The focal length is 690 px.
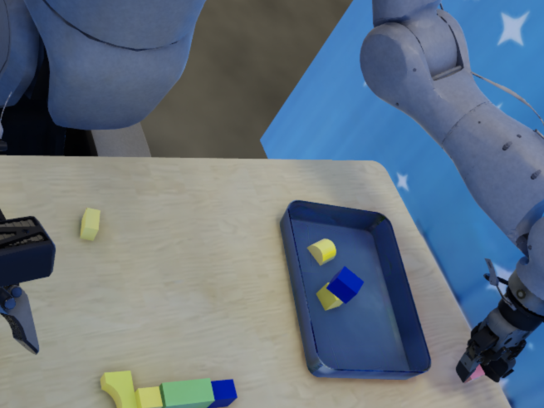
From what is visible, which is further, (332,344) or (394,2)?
(332,344)

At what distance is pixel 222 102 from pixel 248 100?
110 mm

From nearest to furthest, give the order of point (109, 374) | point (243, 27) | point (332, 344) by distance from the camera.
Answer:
1. point (109, 374)
2. point (332, 344)
3. point (243, 27)

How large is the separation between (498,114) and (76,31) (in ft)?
1.689

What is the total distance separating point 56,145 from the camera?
1.366 metres

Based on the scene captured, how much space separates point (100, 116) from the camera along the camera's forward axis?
956 mm

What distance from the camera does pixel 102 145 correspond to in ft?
4.797

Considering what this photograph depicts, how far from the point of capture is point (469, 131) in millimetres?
839

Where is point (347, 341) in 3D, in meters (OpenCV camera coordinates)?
(0.106, 0.194, 0.959)

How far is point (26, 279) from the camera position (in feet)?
1.351

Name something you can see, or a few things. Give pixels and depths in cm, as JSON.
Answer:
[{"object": "dark blue-grey storage box", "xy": [396, 341], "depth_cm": 100.1}, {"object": "small yellow block", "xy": [152, 395], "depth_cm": 75.5}, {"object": "green rectangular block", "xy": [196, 401], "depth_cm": 76.8}, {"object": "yellow arch block", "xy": [126, 404], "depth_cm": 74.6}]

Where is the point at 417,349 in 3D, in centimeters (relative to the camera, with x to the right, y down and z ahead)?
(20.9, 20.9, 97.9)

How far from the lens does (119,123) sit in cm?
99.2

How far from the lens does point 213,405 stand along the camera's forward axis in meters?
0.802

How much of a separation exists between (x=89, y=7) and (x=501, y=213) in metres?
0.537

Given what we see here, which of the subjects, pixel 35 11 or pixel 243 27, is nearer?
pixel 35 11

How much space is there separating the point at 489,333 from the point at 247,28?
1920 millimetres

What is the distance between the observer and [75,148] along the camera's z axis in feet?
4.862
